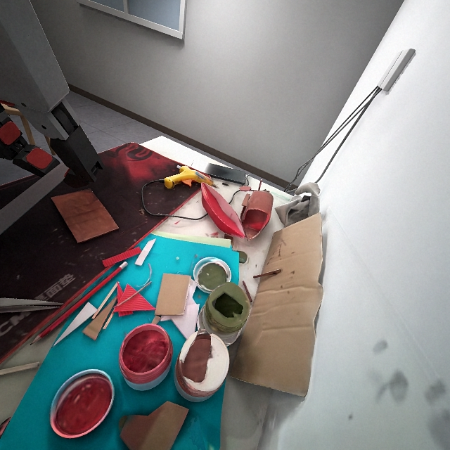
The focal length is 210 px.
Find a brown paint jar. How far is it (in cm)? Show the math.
Position in the image: (211, 357)
Edges: (178, 355), (225, 378)
Apparent size = √((225 - 178)² + (378 - 355)²) = 52 px
Real size ≈ 5.9 cm
Distance from the camera = focal length × real size / apparent size = 210 × 5.9 / 52 = 23.8 cm
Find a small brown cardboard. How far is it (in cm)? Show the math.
Position in the image: (135, 429)
Edges: (127, 416), (177, 436)
Apparent size = √((177 - 127)² + (436 - 416)²) = 54 px
Real size ≈ 5.9 cm
Distance from the camera = focal length × real size / apparent size = 210 × 5.9 / 54 = 22.9 cm
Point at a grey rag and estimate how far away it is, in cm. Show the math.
Position in the image: (301, 207)
Edges: (277, 214), (319, 194)
Apparent size = √((319 - 277)² + (214 - 194)²) = 47 px
Real size ≈ 12.0 cm
Distance from the camera = focal length × real size / apparent size = 210 × 12.0 / 47 = 53.6 cm
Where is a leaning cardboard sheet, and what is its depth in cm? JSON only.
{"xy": [277, 299], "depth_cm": 33.5}
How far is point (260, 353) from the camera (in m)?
0.28
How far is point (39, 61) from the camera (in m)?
0.22
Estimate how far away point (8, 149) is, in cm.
35.0
